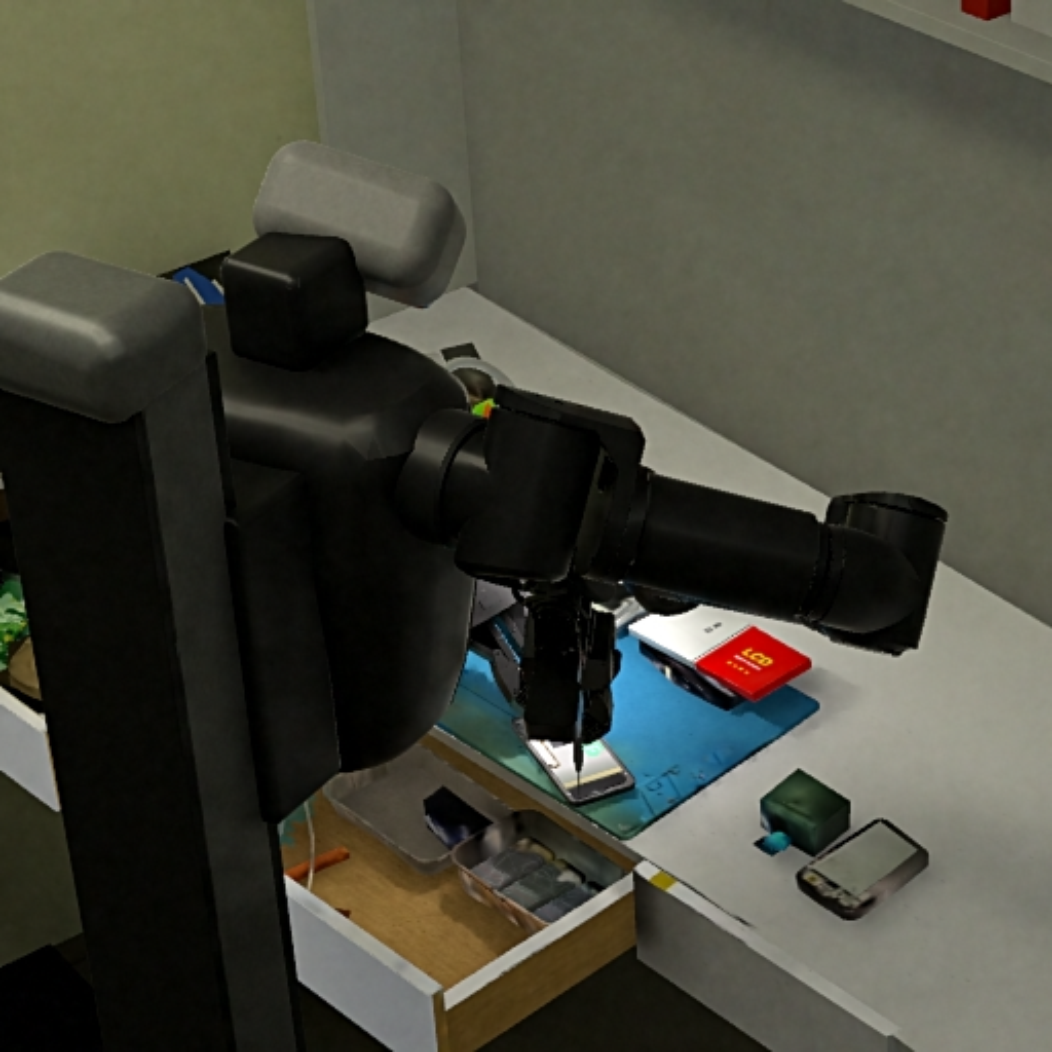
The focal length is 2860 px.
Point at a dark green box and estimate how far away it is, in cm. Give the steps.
Position in the image: (800, 812)
Opposite edges: (769, 791), (840, 836)
Size in the image = √((840 - 769)² + (836 - 791)²) = 84 px
Real size ≈ 7.7 cm
Distance from the camera = focal length × real size / size in the image = 2860 × 7.7 / 84 = 262.2 cm
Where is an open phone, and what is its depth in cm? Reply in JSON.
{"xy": [882, 849], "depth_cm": 260.3}
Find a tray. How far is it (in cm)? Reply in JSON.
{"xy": [539, 829], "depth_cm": 279.1}
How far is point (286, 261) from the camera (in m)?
2.158
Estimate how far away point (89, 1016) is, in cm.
359.8
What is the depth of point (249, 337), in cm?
218.9
